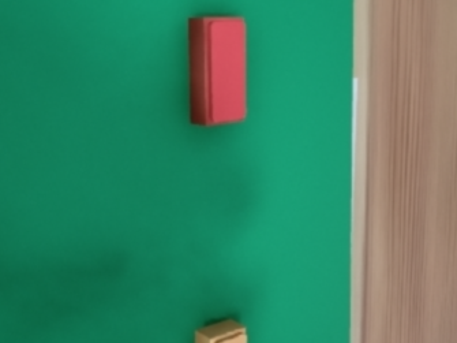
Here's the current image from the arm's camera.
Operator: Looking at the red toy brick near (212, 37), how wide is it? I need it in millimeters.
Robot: Looks like 17 millimetres.
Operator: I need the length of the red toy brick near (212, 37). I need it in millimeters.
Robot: I make the red toy brick near (212, 37) about 31 millimetres.
